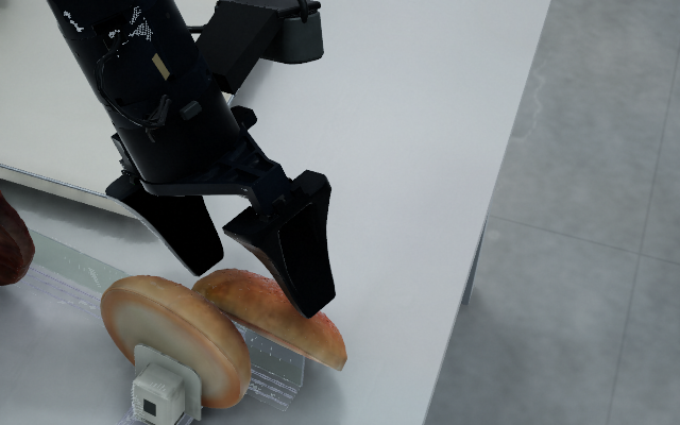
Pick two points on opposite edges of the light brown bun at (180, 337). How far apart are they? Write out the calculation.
Real span: about 9.2 cm
Edges: (103, 294), (250, 377)
Span in pixels = sqrt((250 - 103)^2 + (377 - 294)^2) = 169 px
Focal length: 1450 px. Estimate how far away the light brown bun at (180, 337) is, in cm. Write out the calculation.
Depth = focal length * real span / span in pixels = 1450 * 9.2 / 169 = 78.9 cm
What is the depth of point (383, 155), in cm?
97.3
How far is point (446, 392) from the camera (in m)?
1.77
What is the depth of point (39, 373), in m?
0.83
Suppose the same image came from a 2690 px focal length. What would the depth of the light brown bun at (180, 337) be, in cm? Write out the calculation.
Depth = focal length * real span / span in pixels = 2690 * 9.2 / 169 = 146.4 cm
